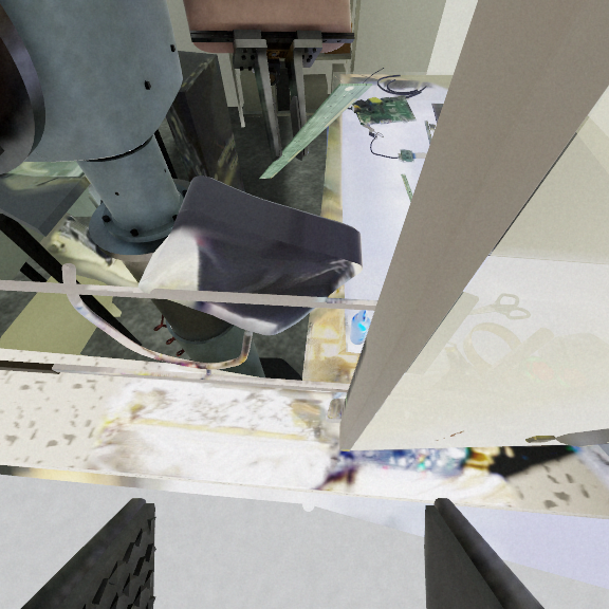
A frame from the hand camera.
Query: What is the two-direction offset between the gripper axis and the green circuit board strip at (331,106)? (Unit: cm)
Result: 2.1 cm to the right, then 18.5 cm up
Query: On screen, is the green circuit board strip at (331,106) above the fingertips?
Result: yes
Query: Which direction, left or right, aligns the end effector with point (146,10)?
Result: left
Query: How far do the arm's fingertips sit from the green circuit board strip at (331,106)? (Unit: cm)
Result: 21.7 cm
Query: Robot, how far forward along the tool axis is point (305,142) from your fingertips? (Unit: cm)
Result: 19.0 cm
